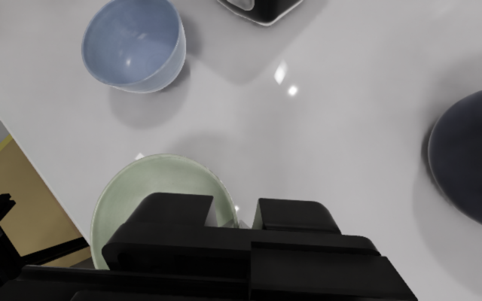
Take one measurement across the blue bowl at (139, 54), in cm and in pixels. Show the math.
Actual size ≈ 13.5 cm
Edge pixels: (81, 46), (186, 46)
Size in pixels = 186 − 81 = 105 px
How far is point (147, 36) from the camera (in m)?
0.257
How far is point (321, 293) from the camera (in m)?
0.029
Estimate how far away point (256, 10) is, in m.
0.215
